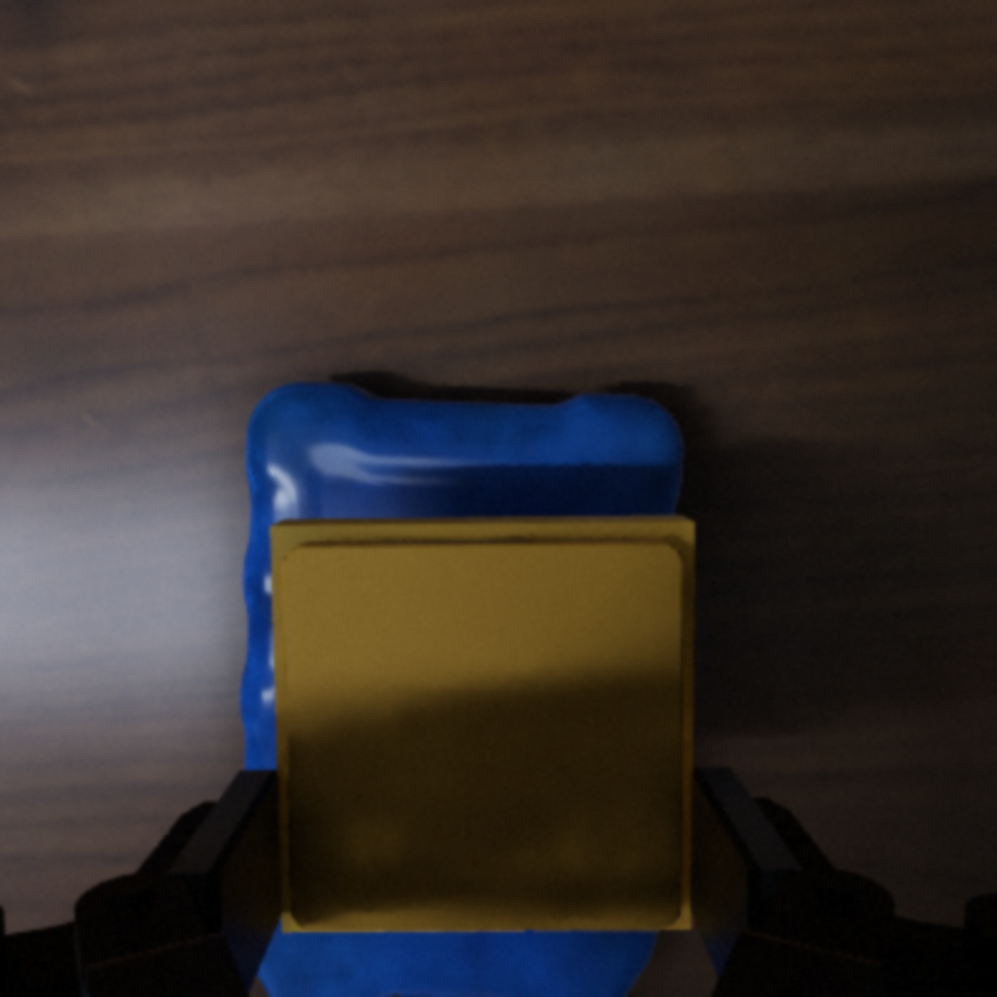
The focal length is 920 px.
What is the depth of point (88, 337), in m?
0.202
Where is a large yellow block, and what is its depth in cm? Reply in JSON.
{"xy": [527, 726], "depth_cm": 13.6}
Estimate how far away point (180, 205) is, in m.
0.200
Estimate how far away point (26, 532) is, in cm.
20.5
